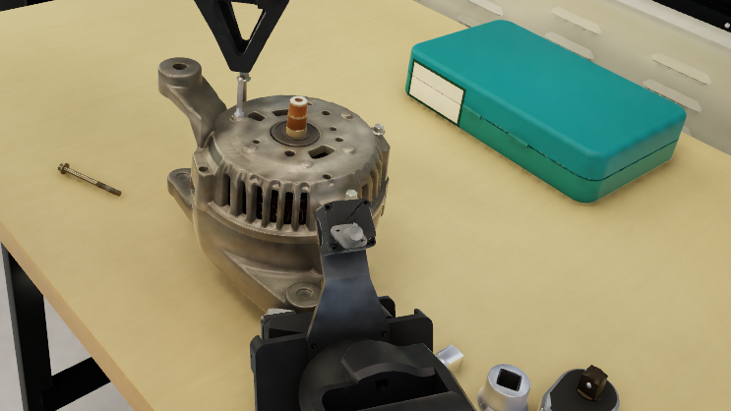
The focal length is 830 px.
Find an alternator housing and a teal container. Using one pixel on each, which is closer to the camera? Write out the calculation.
Alternator housing: pixel (239, 148), depth ≈ 55.0 cm
Teal container: pixel (590, 121), depth ≈ 77.5 cm
Compare the depths: 55.0 < 77.5
Closer: alternator housing
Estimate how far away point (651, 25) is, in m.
0.947
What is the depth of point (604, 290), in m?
0.657
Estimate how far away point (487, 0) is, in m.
1.123
